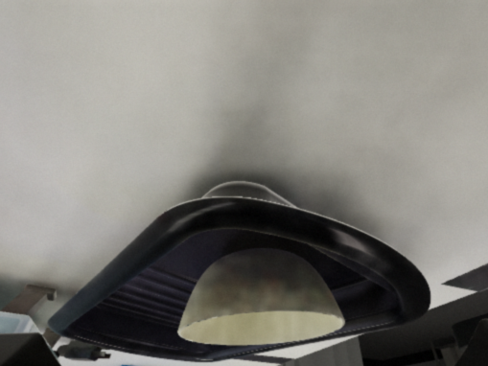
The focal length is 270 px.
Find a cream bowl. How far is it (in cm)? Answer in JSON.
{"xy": [273, 291], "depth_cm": 10.8}
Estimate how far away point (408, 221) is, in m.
0.131
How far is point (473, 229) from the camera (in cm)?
13.4
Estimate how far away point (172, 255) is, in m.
0.161
